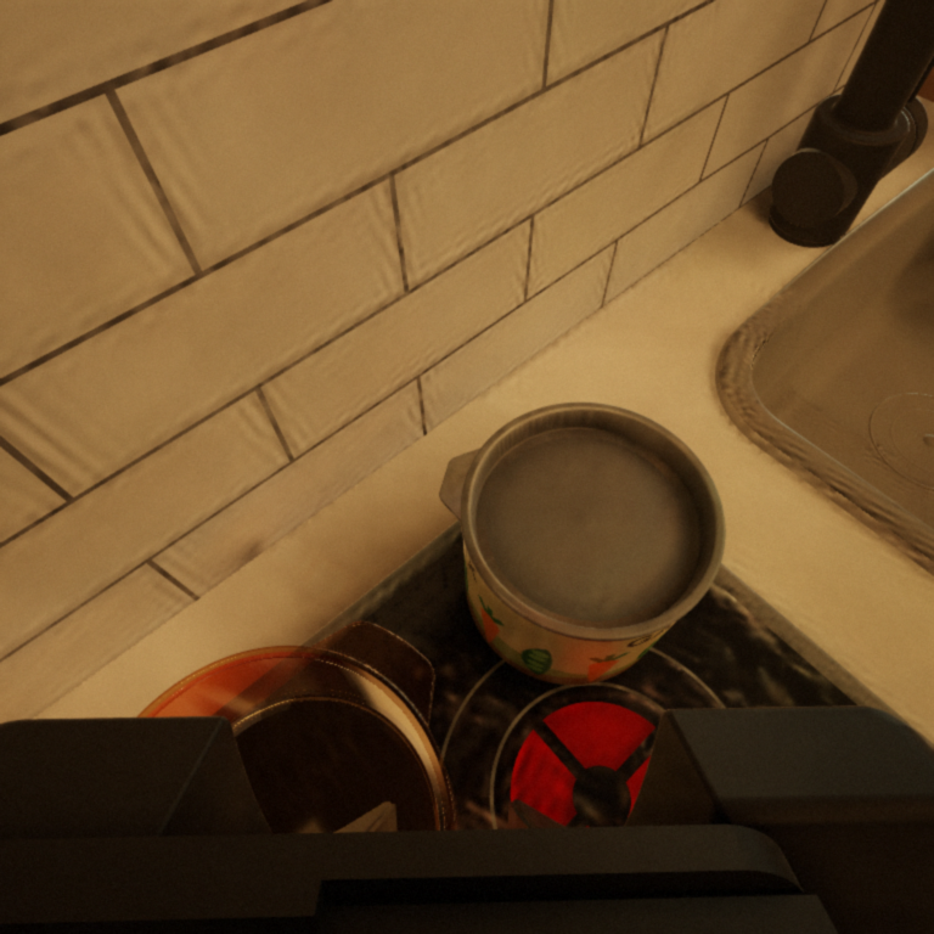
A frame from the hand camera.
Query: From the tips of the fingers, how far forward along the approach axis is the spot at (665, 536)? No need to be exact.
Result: 3 cm.
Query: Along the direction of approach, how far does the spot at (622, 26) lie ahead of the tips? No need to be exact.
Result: Approx. 8 cm.
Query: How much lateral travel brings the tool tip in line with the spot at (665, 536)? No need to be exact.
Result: That's 6 cm right.
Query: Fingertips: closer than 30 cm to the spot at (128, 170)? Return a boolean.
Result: true
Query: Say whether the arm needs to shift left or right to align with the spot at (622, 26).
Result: Going by the photo, right.
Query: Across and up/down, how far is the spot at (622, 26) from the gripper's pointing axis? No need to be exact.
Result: Move the gripper 5 cm right and 18 cm up.
